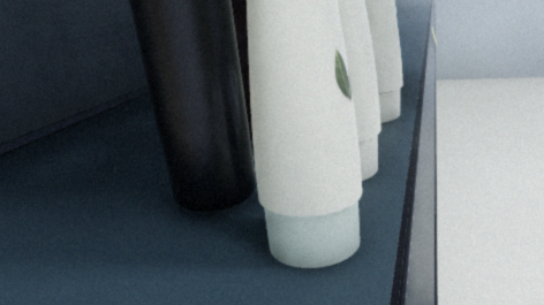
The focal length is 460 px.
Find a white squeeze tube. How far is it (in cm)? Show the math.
Pixel: (314, 90)
Edges: (250, 92), (350, 83)
Size in the image = √((350 - 250)² + (92 - 83)²) = 100 px
Physical size ≈ 3.5 cm
Distance from the camera = focal length × physical size / size in the image = 460 × 3.5 / 100 = 16.1 cm
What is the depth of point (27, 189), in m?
0.278
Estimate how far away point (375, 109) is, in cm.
24.2
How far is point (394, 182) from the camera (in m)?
0.248
